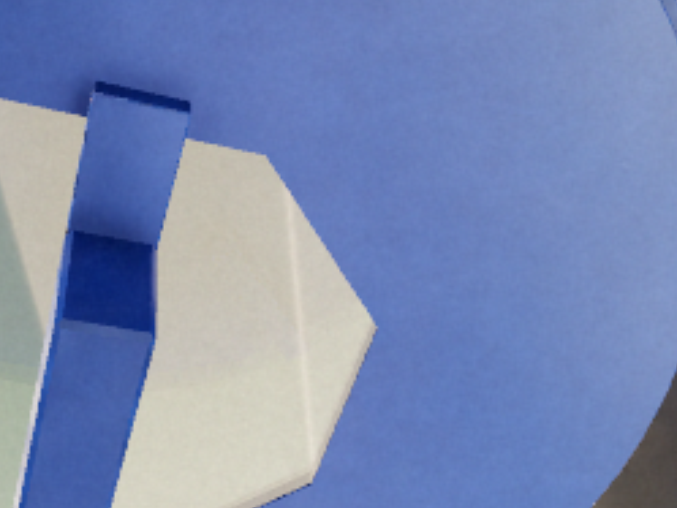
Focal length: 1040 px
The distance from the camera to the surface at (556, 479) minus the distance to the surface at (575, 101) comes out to 48mm.
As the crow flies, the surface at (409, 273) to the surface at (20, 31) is 72mm.
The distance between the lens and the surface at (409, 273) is 174mm.
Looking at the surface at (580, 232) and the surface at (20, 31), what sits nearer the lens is the surface at (20, 31).
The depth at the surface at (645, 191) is 172mm.
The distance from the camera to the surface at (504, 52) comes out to 154mm.
